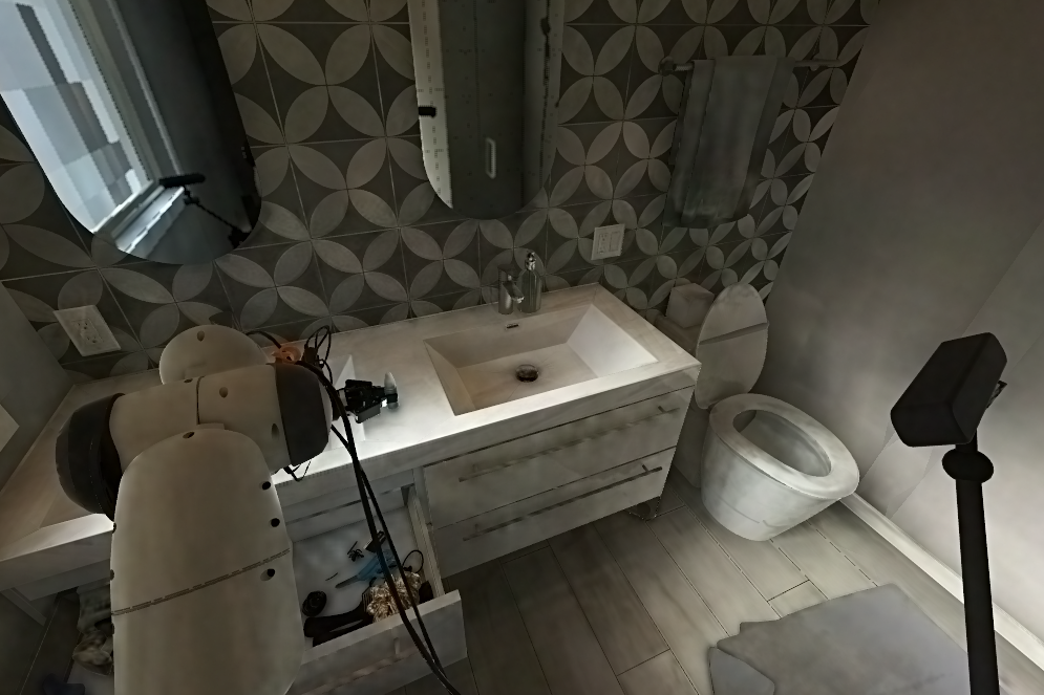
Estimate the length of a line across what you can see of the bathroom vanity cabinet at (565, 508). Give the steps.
Real size ≈ 73.7 cm
Edges: (436, 553), (667, 474)
Size in pixels = √((667 − 436)² + (553 − 474)²) = 244 px
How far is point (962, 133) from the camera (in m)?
1.218
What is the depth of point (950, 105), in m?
1.230
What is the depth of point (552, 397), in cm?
101.2
